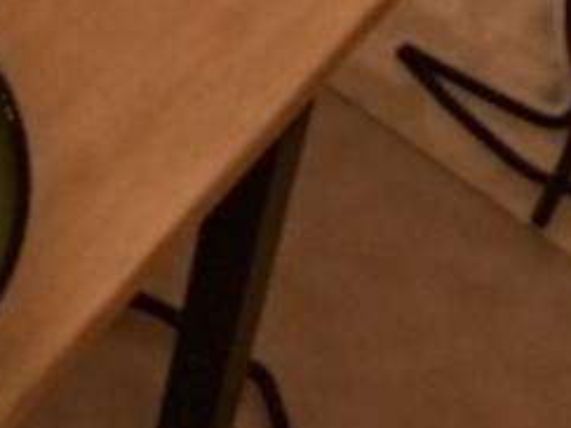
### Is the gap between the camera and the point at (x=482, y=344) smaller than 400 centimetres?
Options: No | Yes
Yes

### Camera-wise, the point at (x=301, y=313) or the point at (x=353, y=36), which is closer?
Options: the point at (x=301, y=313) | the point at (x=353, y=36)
the point at (x=353, y=36)

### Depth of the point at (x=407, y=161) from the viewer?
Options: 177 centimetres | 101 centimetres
177 centimetres

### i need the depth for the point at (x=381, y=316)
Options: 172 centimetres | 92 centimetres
172 centimetres

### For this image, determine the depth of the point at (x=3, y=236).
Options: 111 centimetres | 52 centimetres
111 centimetres

